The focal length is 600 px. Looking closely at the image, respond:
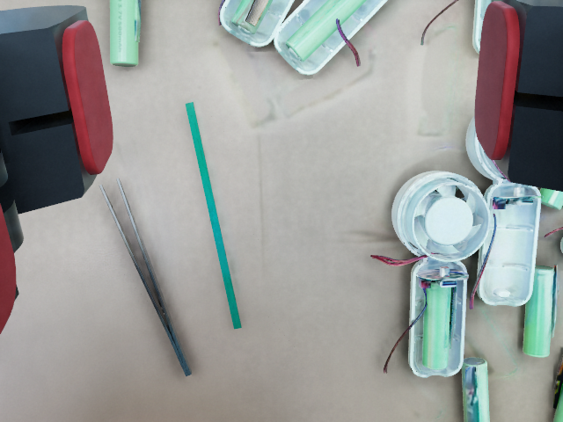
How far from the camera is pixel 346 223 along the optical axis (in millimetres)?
330

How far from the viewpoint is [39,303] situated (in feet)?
1.054

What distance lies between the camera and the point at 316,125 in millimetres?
323

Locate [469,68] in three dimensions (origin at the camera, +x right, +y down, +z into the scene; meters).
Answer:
(0.102, -0.078, 0.327)

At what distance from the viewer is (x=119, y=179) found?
1.028 feet

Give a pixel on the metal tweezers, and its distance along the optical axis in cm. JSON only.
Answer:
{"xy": [175, 343], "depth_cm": 32.2}

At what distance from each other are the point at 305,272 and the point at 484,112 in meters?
0.196

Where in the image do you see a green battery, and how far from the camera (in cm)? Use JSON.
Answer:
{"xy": [480, 400], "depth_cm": 33.2}

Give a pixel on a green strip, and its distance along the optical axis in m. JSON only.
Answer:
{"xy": [205, 177], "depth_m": 0.319}

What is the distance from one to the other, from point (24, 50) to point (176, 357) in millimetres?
237

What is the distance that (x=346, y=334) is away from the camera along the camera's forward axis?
33.7cm

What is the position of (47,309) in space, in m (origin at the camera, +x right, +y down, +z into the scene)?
(-0.125, 0.053, 0.322)

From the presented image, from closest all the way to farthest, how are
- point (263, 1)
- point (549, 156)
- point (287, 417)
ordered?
point (549, 156)
point (263, 1)
point (287, 417)

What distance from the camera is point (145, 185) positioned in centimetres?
31.9

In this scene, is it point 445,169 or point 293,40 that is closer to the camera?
point 293,40

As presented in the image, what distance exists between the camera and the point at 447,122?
0.329m

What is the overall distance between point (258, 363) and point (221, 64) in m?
0.164

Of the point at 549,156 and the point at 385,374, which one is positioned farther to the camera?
the point at 385,374

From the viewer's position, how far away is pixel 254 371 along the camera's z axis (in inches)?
13.17

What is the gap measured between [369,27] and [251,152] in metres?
0.092
